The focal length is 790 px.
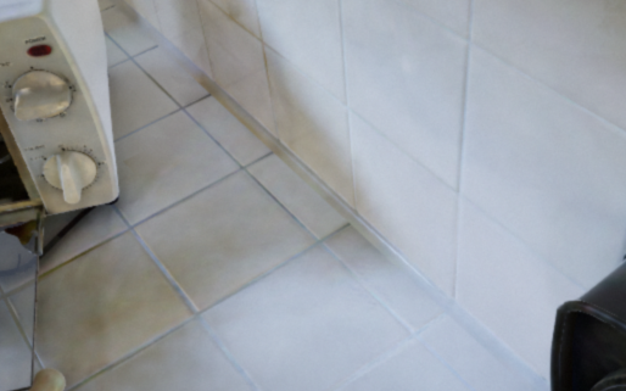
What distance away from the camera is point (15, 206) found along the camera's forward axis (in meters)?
0.624

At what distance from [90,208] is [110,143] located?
7.8cm

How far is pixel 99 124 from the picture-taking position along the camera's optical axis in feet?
1.903

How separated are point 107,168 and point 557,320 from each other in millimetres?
378

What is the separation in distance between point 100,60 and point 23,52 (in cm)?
14.7

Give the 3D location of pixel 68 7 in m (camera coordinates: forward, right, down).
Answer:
(0.575, -0.183, -0.141)

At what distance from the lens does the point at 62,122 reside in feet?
1.871

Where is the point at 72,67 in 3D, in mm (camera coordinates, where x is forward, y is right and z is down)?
(541, -169, -90)

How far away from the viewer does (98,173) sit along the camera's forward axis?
2.002 feet

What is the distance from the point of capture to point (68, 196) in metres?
0.592

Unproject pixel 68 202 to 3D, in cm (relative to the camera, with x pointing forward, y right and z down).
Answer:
(59.7, -18.8, 0.6)

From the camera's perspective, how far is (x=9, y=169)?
0.666 metres

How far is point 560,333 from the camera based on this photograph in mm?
360

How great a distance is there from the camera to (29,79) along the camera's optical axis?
1.760 feet

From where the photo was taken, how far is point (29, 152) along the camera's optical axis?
58.3cm
